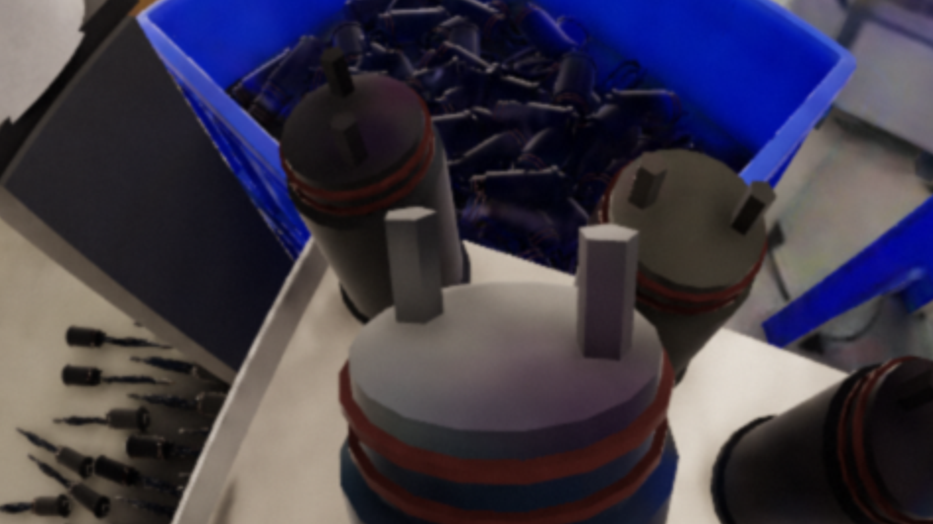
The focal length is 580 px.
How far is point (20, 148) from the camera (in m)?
0.253
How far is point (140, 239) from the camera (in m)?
0.377
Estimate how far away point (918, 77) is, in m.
0.820
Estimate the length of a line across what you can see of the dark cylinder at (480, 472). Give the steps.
Real size ~ 3.8 cm
Edges: (340, 475), (676, 468)
Size in pixels = sqrt((676 - 340)**2 + (475 - 468)**2) = 336 px
